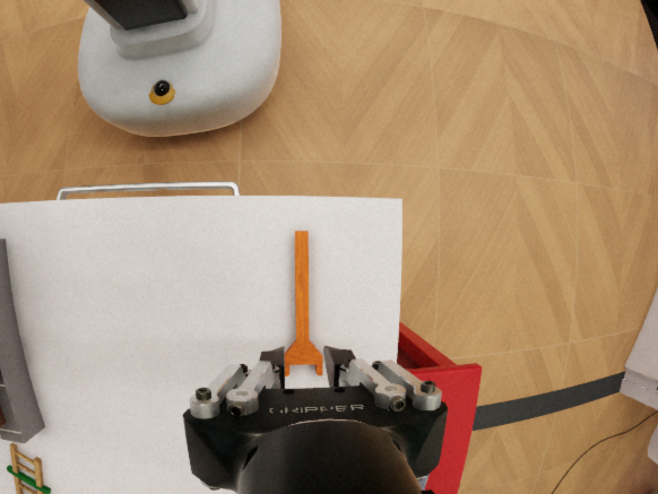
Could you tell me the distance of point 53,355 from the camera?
25.2 cm

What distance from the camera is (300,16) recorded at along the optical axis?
100.5 centimetres

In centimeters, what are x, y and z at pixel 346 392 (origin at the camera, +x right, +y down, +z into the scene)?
(0.7, 5.6, 13.2)

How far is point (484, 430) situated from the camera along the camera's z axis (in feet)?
3.650

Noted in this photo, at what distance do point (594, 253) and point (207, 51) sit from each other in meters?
1.459

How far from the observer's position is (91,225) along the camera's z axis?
255mm

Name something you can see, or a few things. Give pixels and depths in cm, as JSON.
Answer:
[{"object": "forked stick", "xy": [309, 355], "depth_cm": 26.8}, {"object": "ladder", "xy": [39, 470], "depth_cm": 24.2}]

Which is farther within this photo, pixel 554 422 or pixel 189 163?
pixel 554 422

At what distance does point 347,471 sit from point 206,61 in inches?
33.44

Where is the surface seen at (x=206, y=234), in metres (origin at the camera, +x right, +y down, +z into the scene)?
(-0.094, -0.010, 0.266)

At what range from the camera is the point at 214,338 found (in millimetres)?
269

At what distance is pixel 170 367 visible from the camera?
26.5 centimetres

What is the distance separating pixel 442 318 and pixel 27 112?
1.600m

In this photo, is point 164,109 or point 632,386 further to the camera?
point 632,386

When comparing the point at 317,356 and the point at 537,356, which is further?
the point at 537,356

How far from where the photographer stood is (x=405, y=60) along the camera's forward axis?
104.5cm

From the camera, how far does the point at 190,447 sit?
103 mm

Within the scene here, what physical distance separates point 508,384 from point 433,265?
0.543m
